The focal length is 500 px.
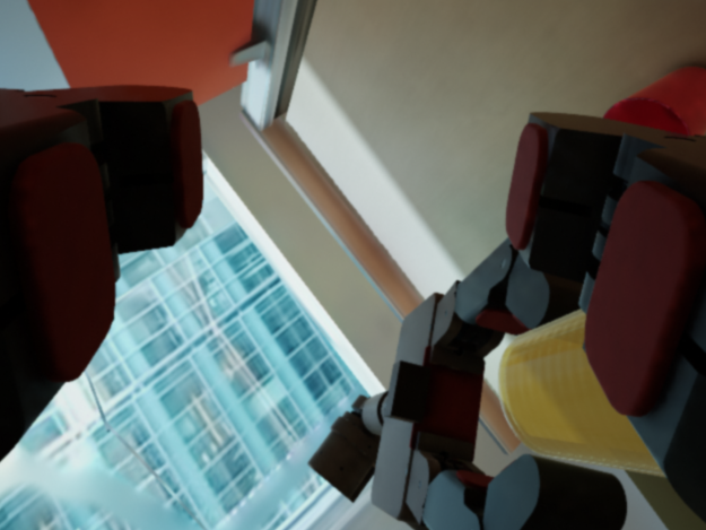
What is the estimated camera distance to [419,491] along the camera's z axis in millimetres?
332

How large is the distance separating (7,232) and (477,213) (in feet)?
2.55

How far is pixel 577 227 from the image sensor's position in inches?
5.03

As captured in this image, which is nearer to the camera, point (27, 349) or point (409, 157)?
point (27, 349)

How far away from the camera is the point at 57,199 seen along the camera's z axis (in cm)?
7.0

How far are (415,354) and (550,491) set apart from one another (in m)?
0.23

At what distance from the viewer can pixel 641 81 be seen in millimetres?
477

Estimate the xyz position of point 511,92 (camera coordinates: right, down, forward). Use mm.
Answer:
(190, -208, 603)

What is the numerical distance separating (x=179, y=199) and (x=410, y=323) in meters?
0.36

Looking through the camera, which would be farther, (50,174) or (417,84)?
(417,84)

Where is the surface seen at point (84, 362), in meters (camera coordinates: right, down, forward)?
(-0.043, 0.015, 0.080)

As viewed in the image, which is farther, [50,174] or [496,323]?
[496,323]

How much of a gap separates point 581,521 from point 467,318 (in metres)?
0.15

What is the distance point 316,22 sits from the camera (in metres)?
0.82

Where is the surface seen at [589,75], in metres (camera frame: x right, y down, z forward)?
(0.242, -0.194, 0.513)

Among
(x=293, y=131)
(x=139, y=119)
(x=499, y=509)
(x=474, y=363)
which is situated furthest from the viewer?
(x=293, y=131)

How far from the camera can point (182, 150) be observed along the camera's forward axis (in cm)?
13.1

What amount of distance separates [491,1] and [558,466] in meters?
0.51

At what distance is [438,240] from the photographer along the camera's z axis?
0.94m

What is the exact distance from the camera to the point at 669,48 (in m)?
0.44

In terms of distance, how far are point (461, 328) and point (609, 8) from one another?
0.33 m

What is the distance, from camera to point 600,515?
19.9 cm

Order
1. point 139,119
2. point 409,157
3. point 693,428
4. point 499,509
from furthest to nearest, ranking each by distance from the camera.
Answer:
point 409,157 → point 499,509 → point 139,119 → point 693,428
